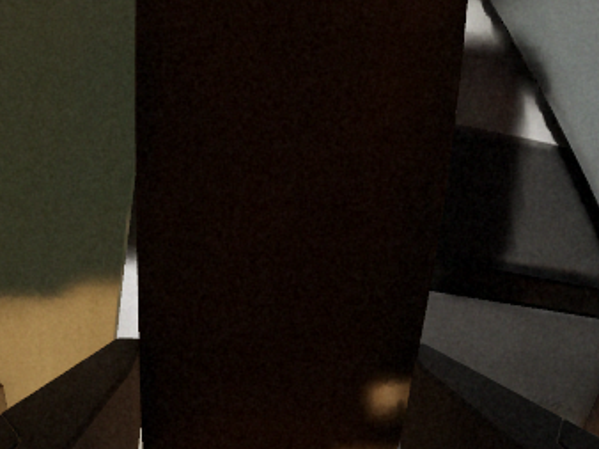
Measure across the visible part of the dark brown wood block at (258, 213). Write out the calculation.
Real size ~ 4.1 cm
Edge pixels: (136, 210), (441, 219)
Size in pixels = sqrt((441 - 136)**2 + (219 - 210)**2) = 305 px
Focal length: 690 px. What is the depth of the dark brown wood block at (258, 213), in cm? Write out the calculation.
Distance = focal length * real size / size in pixels = 690 * 4.1 / 305 = 9.3 cm
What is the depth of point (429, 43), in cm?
8.2
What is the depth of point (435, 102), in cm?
8.4
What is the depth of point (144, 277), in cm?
9.4
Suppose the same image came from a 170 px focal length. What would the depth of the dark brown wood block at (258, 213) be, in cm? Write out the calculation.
Distance = focal length * real size / size in pixels = 170 * 4.1 / 305 = 2.3 cm
